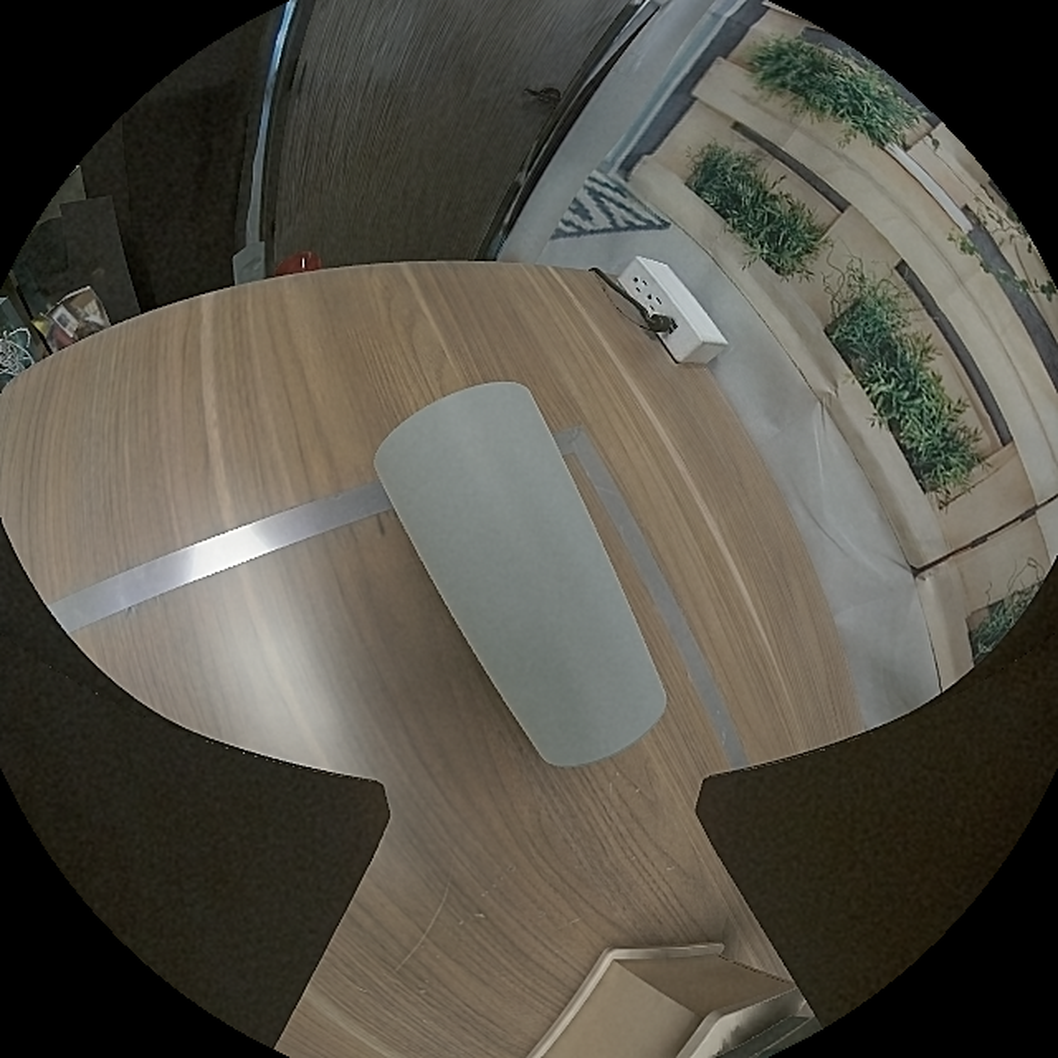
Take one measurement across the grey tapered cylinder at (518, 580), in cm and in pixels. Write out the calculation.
Actual span ≈ 7.3 cm
Edge pixels: (452, 614), (600, 540)
Apparent span = √((600 - 452)² + (614 - 540)²) = 165 px
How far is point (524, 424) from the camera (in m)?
0.168
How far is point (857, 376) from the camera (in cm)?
29.3
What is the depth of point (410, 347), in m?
0.262
